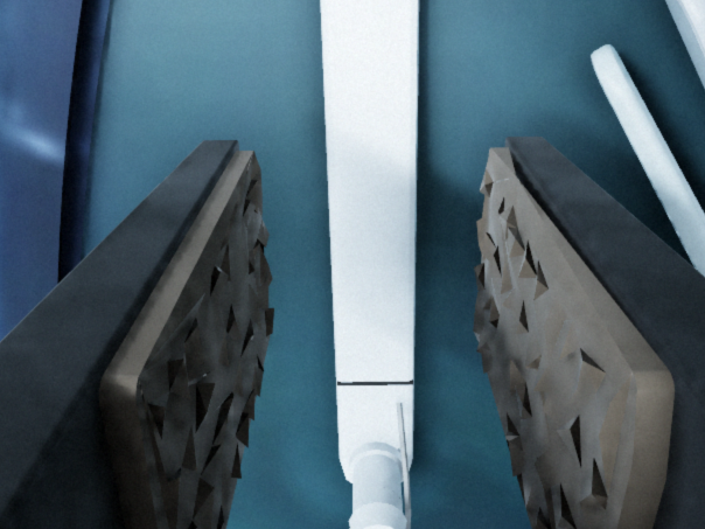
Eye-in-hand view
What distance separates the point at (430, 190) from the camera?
Approx. 4.2 in

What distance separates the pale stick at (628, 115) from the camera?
Approx. 3.4 in

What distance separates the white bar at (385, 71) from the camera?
Approx. 3.7 in

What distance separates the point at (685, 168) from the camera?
Approx. 4.1 in

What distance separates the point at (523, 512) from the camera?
Approx. 5.4 in

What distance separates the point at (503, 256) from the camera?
Approx. 2.6 in

